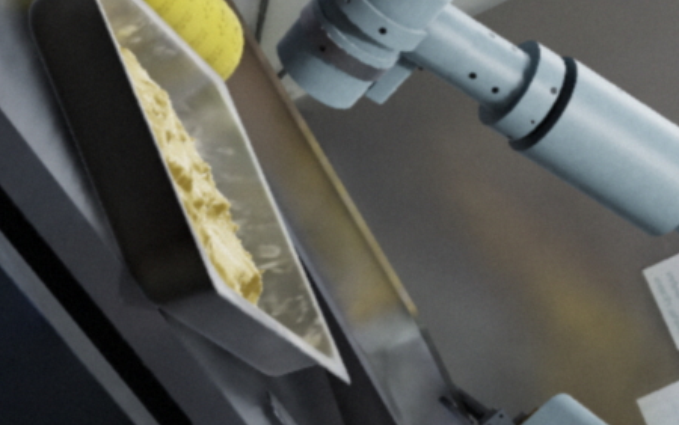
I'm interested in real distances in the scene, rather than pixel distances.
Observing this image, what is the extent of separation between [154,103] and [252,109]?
1.592ft

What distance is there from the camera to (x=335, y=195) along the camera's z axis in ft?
9.529

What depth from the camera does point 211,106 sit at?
2832mm

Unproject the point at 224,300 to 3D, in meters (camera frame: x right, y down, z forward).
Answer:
(-0.094, 0.072, 2.389)

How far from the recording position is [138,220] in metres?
2.322

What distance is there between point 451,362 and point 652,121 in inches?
47.29

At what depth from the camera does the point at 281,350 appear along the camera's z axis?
2635mm

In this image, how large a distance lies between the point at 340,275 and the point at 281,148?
171 millimetres

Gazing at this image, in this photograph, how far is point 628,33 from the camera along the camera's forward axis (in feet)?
10.747

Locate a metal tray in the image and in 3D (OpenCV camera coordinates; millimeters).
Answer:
[285,335], at (-46, 105, 2521)

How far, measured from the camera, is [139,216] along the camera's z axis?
7.619 ft

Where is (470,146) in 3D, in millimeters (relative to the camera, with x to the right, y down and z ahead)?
(145, -73, 3272)

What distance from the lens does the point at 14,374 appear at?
92.80 inches

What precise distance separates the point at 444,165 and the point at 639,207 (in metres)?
1.292

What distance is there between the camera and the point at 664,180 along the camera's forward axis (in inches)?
77.72
